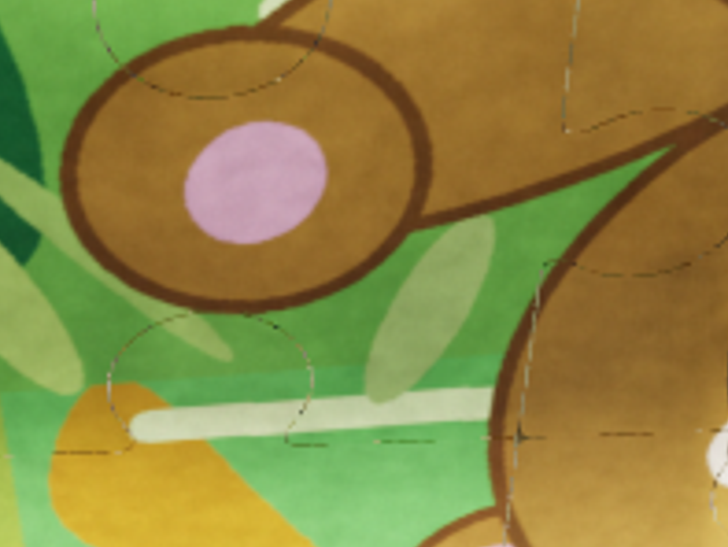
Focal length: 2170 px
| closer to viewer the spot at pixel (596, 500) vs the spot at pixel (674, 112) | the spot at pixel (674, 112) |
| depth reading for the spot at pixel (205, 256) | 13 centimeters |
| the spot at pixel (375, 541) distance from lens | 15 centimeters |
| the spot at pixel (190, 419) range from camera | 14 centimeters |
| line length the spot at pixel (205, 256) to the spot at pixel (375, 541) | 3 centimeters |
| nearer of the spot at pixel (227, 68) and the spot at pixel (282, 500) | the spot at pixel (227, 68) |
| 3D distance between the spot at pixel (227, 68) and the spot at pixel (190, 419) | 3 centimeters |
